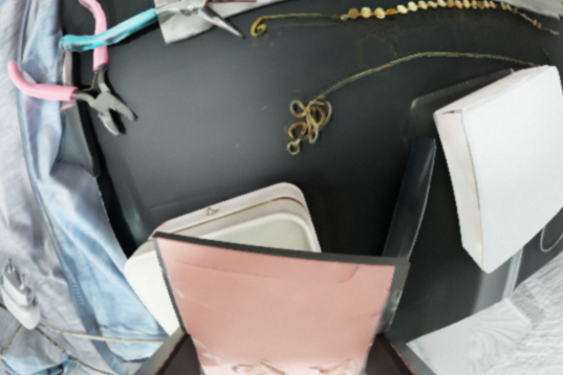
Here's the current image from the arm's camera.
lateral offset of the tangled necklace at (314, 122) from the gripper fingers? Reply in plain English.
Best guess: 0.015 m right.

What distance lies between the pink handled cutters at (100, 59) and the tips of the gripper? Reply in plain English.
I estimate 0.180 m.

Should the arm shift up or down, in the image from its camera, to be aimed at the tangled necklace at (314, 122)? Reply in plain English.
Move the hand up.

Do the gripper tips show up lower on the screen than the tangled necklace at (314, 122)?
Yes.

